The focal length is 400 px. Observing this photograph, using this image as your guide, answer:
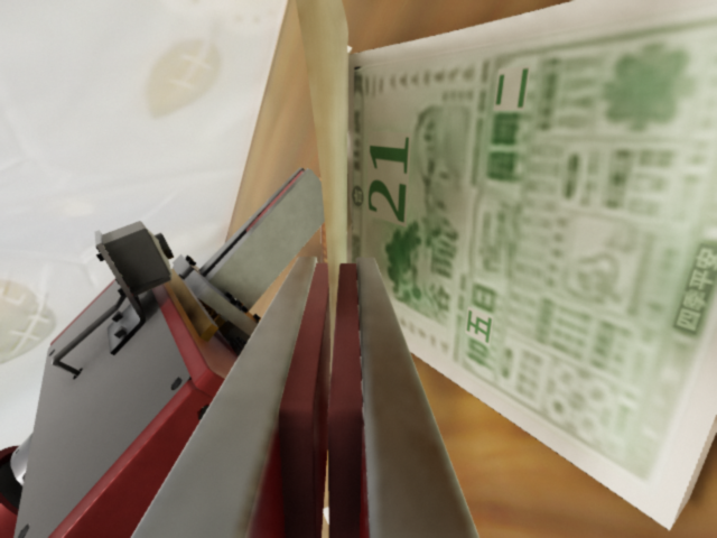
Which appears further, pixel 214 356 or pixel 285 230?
pixel 285 230

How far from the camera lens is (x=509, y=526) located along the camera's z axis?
0.562 feet

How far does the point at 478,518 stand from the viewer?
0.187 metres

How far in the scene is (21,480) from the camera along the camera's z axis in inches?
6.06

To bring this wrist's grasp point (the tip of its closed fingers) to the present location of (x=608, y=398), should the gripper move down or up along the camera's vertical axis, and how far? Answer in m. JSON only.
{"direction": "down", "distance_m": 0.026}

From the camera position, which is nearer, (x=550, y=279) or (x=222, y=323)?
(x=550, y=279)

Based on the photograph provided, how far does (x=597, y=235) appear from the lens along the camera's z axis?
10.4 centimetres

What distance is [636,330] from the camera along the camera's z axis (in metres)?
0.101

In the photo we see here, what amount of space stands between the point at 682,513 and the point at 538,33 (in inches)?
5.52

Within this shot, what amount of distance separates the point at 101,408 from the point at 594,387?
0.157m

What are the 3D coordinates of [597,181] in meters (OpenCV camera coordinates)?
(0.061, -0.022, 0.102)

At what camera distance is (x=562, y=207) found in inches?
4.34

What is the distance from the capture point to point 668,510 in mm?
102

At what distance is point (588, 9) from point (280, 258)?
0.147 metres

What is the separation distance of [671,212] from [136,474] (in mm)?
150

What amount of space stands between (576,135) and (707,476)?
3.85 inches

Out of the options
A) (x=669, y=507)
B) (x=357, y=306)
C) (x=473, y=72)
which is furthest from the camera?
(x=473, y=72)

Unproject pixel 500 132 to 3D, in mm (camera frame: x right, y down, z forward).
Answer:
(43, -42, 122)

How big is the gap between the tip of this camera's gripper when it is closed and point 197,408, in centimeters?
6.3

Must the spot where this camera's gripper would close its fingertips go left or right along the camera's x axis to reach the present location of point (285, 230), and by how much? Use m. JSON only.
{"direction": "left", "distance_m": 0.031}

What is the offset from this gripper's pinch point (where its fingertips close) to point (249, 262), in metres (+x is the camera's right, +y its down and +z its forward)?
(-0.046, -0.013, 0.108)

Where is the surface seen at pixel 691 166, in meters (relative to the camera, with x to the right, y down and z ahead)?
(0.072, -0.022, 0.086)

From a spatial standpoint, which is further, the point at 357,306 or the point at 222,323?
the point at 222,323

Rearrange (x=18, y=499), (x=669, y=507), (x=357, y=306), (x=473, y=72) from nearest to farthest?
(x=357, y=306) → (x=669, y=507) → (x=473, y=72) → (x=18, y=499)

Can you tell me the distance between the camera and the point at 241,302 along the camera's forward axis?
0.614ft

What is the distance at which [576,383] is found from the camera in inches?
4.60

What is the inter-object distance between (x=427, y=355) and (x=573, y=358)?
0.065 meters
